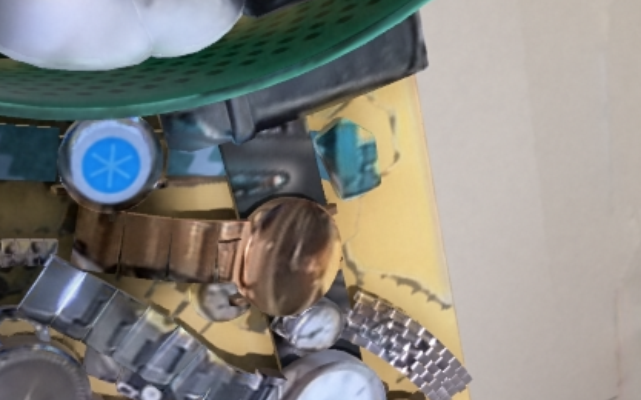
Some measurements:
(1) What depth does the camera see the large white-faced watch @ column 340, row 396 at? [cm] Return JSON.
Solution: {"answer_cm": 26.9}
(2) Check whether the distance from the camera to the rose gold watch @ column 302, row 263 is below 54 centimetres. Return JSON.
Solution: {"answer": true}
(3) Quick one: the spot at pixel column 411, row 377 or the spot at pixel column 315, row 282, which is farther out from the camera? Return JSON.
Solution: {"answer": "spot at pixel column 411, row 377"}
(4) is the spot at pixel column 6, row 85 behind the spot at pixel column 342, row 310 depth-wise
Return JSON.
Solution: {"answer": false}
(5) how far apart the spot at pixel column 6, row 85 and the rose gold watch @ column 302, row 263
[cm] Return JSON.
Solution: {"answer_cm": 11.2}
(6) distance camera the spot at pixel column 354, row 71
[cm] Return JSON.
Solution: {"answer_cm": 23.9}
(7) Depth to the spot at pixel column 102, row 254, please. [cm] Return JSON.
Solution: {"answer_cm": 22.8}
